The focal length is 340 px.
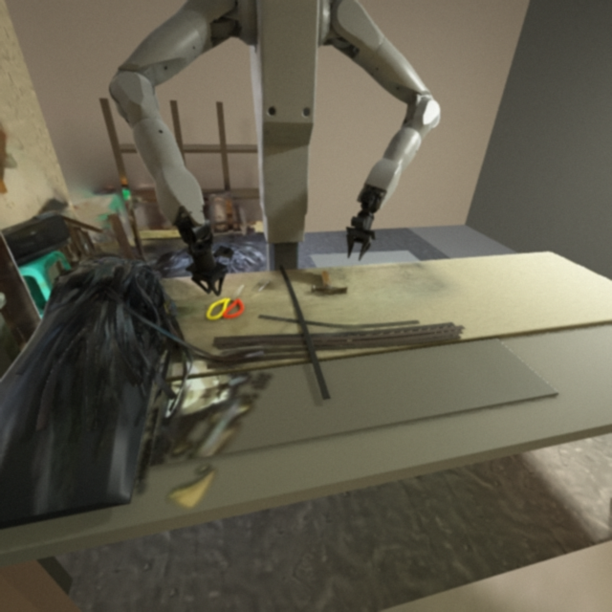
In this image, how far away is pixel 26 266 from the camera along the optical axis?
1.956 m

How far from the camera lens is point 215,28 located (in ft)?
3.520

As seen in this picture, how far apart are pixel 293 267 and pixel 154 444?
3.398 ft

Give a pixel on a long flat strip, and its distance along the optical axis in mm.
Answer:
[343,346], 905 mm

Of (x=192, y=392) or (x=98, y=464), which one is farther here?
(x=192, y=392)

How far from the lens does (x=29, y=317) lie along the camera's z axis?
137.2 centimetres

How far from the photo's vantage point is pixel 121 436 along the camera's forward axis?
0.610 m

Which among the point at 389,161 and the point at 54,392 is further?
the point at 389,161

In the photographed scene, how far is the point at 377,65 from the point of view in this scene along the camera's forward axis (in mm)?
1197

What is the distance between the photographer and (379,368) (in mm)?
859

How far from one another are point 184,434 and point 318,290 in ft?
2.058

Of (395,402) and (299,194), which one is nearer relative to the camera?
(395,402)

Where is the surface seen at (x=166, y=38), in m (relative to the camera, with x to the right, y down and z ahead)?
(-0.396, -0.761, 0.960)

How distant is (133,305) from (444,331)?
2.937 feet

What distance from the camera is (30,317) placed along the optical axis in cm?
137.4

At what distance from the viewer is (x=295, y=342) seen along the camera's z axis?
91.4 centimetres

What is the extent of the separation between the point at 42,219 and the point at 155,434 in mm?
2099

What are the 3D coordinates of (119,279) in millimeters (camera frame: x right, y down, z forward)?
(-535, -75, 965)

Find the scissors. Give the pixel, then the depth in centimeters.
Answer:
(232,297), 109.6 centimeters
